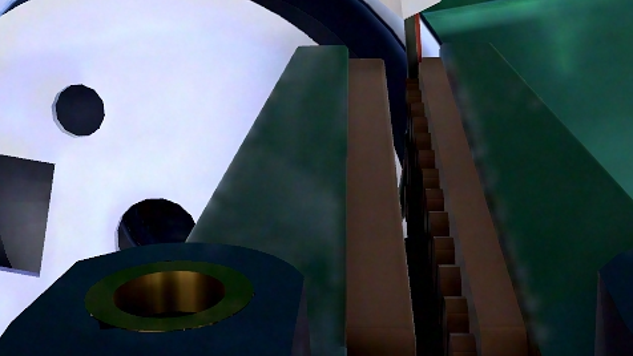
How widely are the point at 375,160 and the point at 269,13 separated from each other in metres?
0.048

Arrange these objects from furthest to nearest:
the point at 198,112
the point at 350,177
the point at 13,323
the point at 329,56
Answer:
the point at 198,112
the point at 329,56
the point at 350,177
the point at 13,323

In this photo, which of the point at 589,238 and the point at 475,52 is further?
the point at 475,52

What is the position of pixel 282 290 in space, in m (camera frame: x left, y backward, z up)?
(0.001, -0.042, -0.004)

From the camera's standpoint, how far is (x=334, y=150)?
73 millimetres

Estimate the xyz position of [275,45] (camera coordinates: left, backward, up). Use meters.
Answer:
(0.004, -0.119, 0.013)

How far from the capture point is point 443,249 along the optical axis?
6.4 centimetres

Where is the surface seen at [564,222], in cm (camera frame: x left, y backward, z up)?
(-1.3, -6.0, -0.2)

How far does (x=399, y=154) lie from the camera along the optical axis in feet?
0.461

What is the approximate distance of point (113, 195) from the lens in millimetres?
122

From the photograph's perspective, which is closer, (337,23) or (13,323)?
(13,323)

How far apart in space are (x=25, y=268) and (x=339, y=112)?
0.244 ft

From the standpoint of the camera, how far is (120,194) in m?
0.122

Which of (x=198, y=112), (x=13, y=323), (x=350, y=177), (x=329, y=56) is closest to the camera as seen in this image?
(x=13, y=323)

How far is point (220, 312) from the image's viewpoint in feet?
0.132

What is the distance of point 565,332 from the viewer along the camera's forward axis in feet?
0.160

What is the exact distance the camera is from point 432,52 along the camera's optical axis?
12.8 centimetres

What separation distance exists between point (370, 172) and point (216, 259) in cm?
2.8

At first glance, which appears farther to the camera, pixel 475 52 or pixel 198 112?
pixel 198 112

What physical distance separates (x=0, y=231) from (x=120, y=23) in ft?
0.124

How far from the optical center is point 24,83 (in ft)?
0.394
